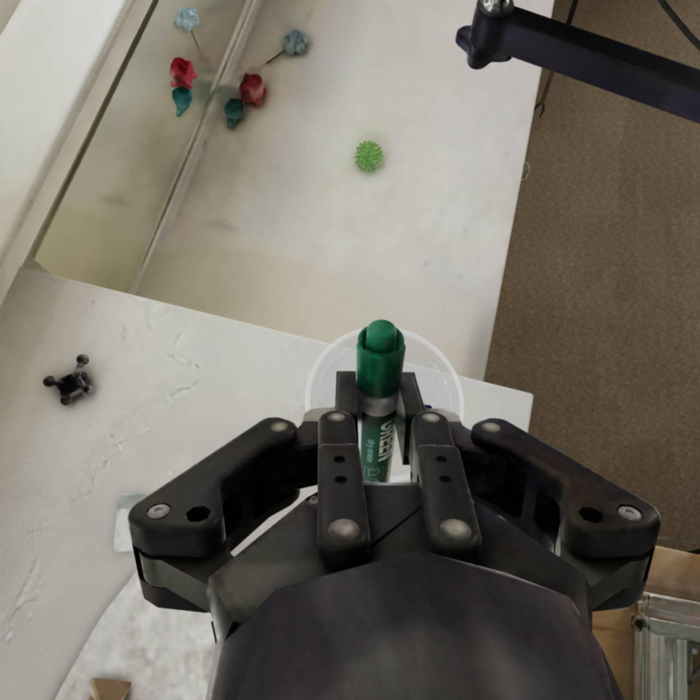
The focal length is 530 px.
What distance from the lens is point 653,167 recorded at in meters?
1.77

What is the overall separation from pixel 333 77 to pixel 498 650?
0.85 metres

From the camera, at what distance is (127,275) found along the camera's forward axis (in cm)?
65.4

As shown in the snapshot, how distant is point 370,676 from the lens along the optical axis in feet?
0.23

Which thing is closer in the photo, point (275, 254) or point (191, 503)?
point (191, 503)

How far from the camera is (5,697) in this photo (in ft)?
1.19

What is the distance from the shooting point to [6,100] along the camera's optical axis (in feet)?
1.38

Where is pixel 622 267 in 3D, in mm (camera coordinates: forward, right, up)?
(1660, 849, 257)

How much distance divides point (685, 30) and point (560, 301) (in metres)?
1.36

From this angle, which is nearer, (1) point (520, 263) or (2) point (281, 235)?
(2) point (281, 235)

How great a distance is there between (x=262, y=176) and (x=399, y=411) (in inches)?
24.17

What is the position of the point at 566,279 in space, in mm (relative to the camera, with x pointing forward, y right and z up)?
(1646, 669, 218)

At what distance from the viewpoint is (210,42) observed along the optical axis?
720mm

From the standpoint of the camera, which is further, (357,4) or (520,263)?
(520,263)

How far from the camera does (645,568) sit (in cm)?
13.1

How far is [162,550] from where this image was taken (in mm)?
127

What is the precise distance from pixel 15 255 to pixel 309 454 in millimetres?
408
